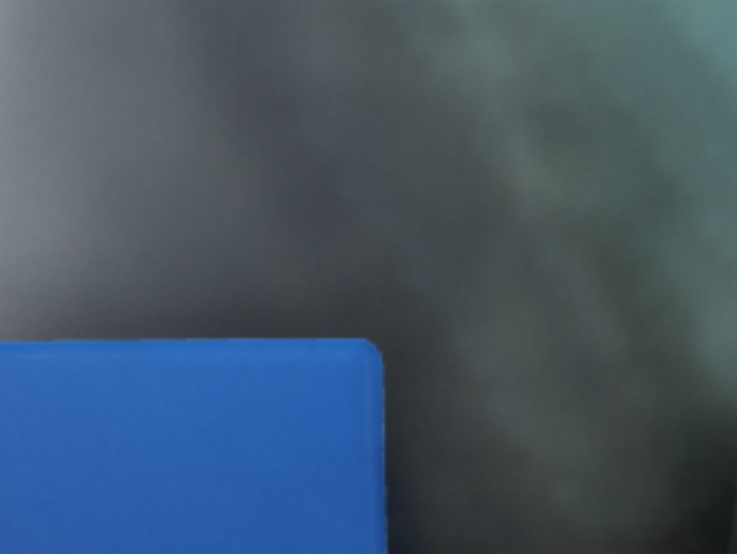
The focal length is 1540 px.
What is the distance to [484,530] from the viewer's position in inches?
5.50

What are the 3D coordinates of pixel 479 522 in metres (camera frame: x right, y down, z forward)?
(0.010, 0.022, 0.140)

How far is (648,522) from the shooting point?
14.1 cm

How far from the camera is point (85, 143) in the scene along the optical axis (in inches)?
5.69

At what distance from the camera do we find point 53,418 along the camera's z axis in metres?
0.105

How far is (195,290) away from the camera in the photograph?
0.142 metres

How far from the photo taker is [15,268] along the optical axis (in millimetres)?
142

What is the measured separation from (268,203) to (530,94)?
27 mm

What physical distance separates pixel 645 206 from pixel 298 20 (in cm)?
3.7

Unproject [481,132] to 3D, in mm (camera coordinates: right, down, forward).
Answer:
(11, -14, 147)

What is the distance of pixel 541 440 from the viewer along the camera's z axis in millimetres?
142

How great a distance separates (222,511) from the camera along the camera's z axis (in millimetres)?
104

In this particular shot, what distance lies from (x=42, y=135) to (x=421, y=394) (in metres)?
0.043

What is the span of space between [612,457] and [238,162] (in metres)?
0.044

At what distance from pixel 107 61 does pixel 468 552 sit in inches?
2.25

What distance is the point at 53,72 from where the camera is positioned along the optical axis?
0.478ft

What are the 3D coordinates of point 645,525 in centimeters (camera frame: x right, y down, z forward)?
(2.5, 2.3, 14.1)

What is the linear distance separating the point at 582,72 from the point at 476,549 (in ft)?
0.152
